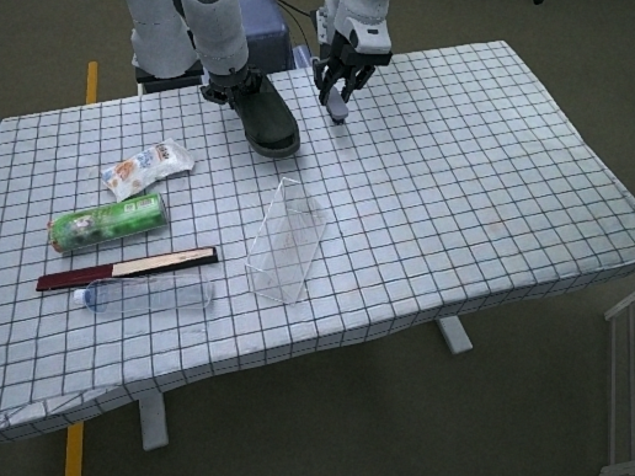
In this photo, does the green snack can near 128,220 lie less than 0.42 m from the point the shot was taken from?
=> no
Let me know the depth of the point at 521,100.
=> 1.143 m
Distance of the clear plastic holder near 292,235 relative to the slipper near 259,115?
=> 0.274 m
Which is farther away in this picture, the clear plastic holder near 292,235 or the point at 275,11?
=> the point at 275,11
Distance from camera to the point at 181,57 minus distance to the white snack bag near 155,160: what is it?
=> 0.164 m
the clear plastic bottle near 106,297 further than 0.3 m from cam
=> yes
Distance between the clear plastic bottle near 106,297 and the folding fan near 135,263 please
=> 0.095 m
